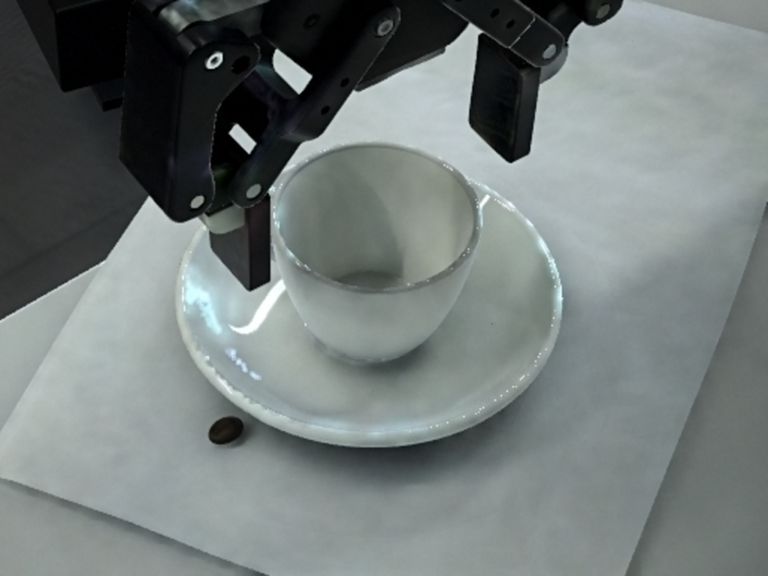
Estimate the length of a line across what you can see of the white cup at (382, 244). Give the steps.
Real size ≈ 6.5 cm
Endpoints: (332, 146), (429, 336)
Size in pixels = √((429 - 332)² + (336 - 146)²) = 213 px
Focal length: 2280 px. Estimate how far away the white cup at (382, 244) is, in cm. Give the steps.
Distance = focal length × real size / size in pixels = 2280 × 6.5 / 213 = 69.6 cm
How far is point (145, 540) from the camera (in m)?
0.665
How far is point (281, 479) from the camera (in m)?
0.676
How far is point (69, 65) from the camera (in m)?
1.866
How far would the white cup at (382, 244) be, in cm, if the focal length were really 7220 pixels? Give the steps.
Distance = focal length × real size / size in pixels = 7220 × 6.5 / 213 = 220.3 cm
